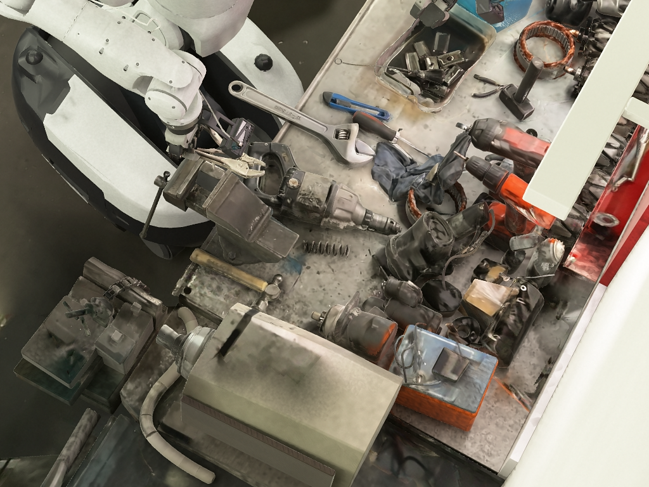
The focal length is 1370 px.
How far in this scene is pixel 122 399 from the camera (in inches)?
104.49

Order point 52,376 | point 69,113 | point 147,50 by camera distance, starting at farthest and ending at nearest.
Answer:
1. point 69,113
2. point 52,376
3. point 147,50

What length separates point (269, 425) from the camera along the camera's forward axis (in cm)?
235.4

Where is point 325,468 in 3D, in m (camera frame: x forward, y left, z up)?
(2.338, -0.002, -0.385)

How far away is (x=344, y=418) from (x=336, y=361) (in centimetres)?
10.4

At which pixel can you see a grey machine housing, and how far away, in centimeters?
[311,395], 235.8 centimeters

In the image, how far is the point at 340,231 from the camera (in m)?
2.80

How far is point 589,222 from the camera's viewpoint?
2710 mm

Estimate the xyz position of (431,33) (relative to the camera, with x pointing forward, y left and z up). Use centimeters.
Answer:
(299.5, -23.4, 46.0)

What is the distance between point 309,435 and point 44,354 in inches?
21.80

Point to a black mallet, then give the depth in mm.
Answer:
[510, 96], 2922 mm

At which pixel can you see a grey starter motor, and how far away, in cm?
(357, 338), 261.4 cm

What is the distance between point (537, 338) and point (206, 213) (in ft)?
2.31

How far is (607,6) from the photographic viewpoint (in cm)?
289.3

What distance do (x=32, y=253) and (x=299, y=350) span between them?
56.89 inches

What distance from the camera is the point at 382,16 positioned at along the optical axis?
9.925ft

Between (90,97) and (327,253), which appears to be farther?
(90,97)

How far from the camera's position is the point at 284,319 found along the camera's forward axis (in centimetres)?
271.2

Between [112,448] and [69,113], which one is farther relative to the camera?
[69,113]

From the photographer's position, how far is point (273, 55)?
351.7 cm

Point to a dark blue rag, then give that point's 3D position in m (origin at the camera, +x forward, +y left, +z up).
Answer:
(399, 168), at (2.858, -0.157, 0.157)
